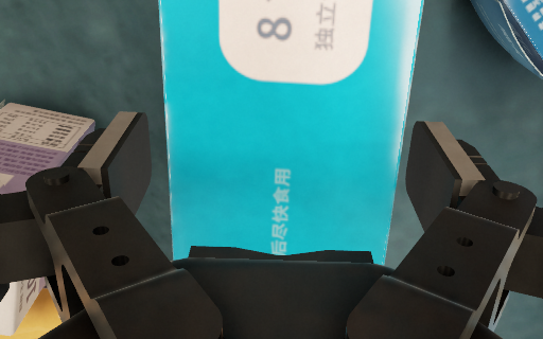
Camera-to-point at column 45, row 17 range in inches? Format: JSON Answer: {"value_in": 9.6}
Say how far the point at column 448, row 280 is from the point at column 216, row 52. Give it in inches. Format: JSON Answer: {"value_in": 2.6}
I'd like to know the distance between the point at column 290, row 22 and the point at column 364, row 110. Give it in inches. Format: JSON Answer: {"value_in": 1.0}
How far does the camera sit from the point at column 290, row 22 in inches? Format: JSON Answer: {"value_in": 4.3}
Is the point at column 448, row 280 in front of the point at column 89, row 201, as seen from the camera? Format: JSON Answer: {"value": true}
For this image, determine the depth of the point at column 364, row 110. Give it in inches. Format: JSON Answer: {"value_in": 4.6}
Let me check the distance from the point at column 89, row 201 to the point at column 45, row 17. Give it in inches. Format: JSON Answer: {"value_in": 6.9}
